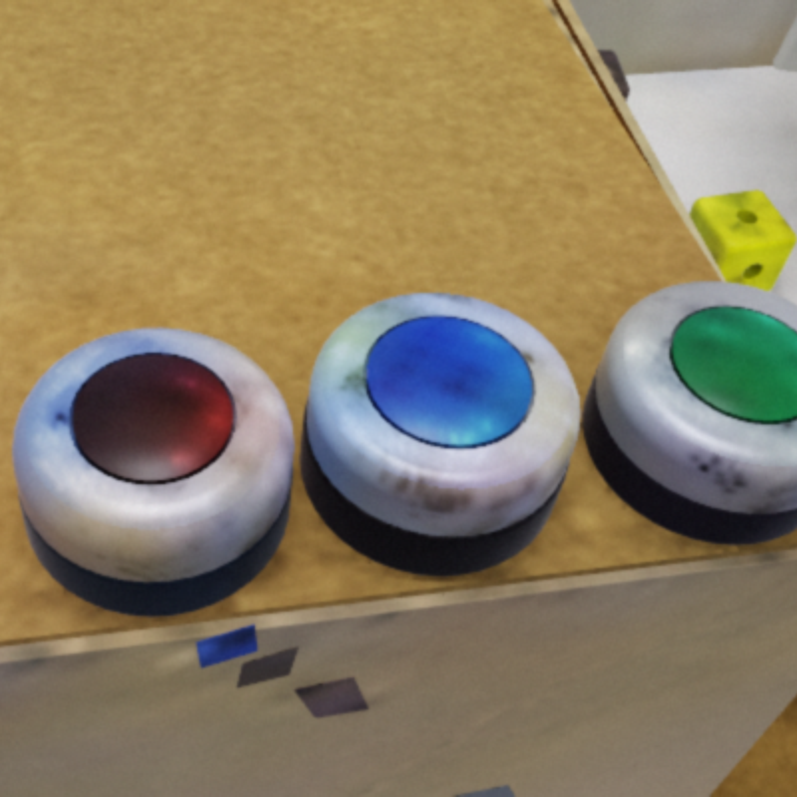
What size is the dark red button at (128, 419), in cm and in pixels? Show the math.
Real size ≈ 3.9 cm
Endpoints: (72, 419), (232, 419)
Size in the image = 232 - 72 = 160 px
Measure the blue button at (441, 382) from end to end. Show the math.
Real size ≈ 4.2 cm
Endpoints: (367, 382), (531, 382)
Size in the image = 531 - 367 = 164 px
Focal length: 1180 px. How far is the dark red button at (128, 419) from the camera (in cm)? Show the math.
Distance = focal length × real size / size in the image = 1180 × 3.9 / 160 = 28.8 cm
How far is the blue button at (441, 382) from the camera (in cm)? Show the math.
Distance = focal length × real size / size in the image = 1180 × 4.2 / 164 = 30.2 cm
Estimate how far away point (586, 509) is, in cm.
32.6
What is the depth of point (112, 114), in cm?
42.7
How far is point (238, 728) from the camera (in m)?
0.344
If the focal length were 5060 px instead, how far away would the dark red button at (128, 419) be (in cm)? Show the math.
Distance = focal length × real size / size in the image = 5060 × 3.9 / 160 = 123.3 cm
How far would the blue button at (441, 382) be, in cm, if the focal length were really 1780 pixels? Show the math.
Distance = focal length × real size / size in the image = 1780 × 4.2 / 164 = 45.6 cm
